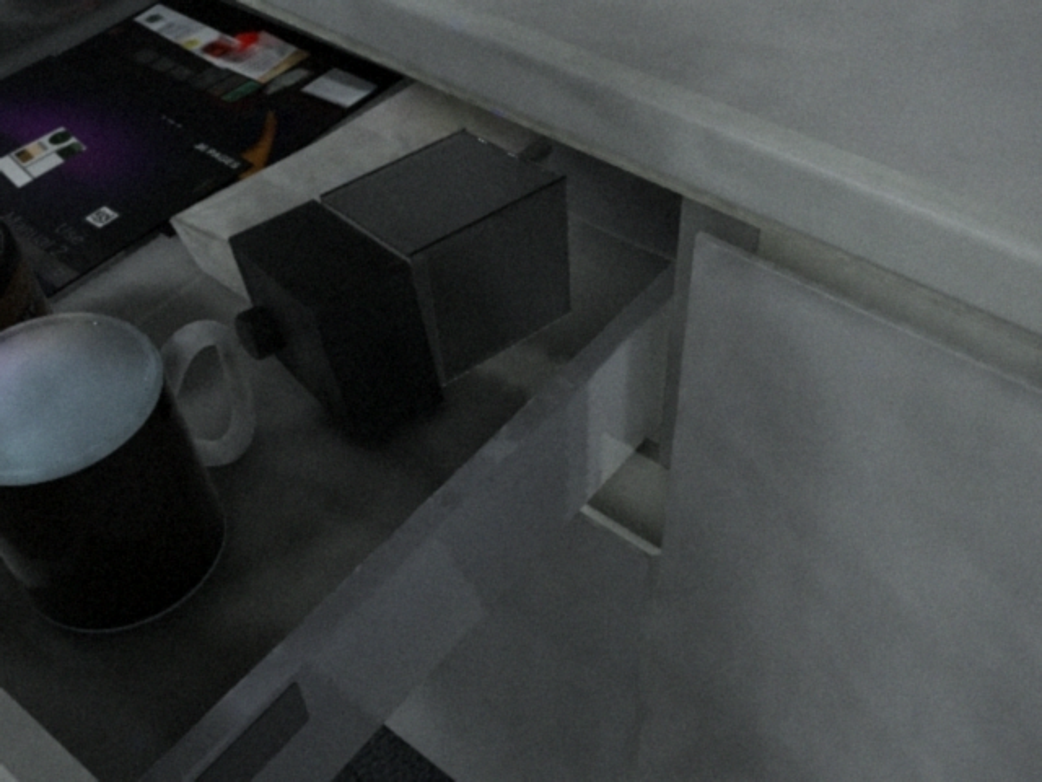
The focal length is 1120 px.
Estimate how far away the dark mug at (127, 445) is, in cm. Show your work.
Physical size: about 12.6 cm
Edges: (127, 322), (127, 628)
Size in pixels = 628 - 322 = 306 px
Depth = focal length * physical size / size in pixels = 1120 * 12.6 / 306 = 46.1 cm
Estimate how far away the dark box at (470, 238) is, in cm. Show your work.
Physical size: about 10.9 cm
Edges: (419, 148), (527, 337)
Size in pixels = sqrt((527 - 419)^2 + (337 - 148)^2) = 218 px
Depth = focal length * physical size / size in pixels = 1120 * 10.9 / 218 = 56.0 cm
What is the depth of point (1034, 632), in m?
0.41
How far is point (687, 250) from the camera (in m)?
0.44
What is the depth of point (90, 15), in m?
0.79
